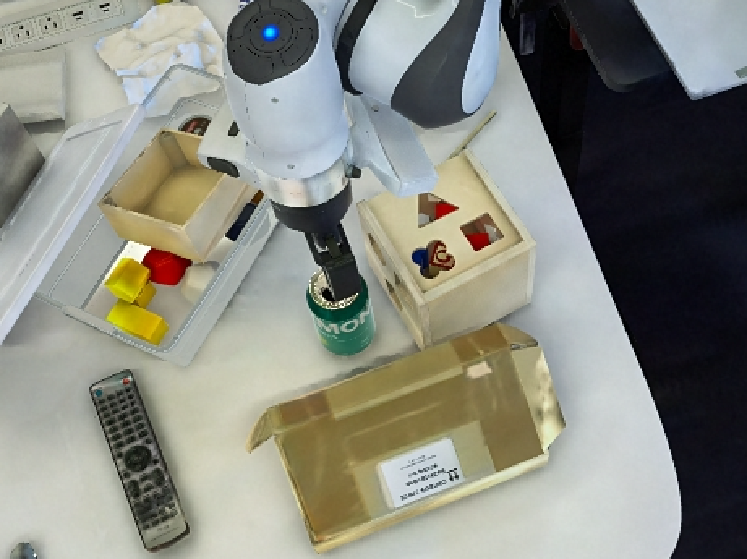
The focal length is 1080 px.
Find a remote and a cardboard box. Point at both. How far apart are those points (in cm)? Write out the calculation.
Remote: pixel (146, 507), depth ≈ 113.0 cm
Cardboard box: pixel (383, 446), depth ≈ 108.1 cm
Offset across the image ≈ 25.9 cm
Depth offset = 113.0 − 108.1 = 4.9 cm
Distance = √(offset across the image² + depth offset²) = √(25.9² + 4.9²) = 26.4 cm
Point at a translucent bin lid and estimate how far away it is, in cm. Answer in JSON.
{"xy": [98, 148], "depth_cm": 124.7}
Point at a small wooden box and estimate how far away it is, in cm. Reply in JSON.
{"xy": [154, 192], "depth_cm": 131.1}
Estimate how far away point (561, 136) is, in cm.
174.8
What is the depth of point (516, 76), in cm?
139.4
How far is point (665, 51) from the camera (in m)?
1.208
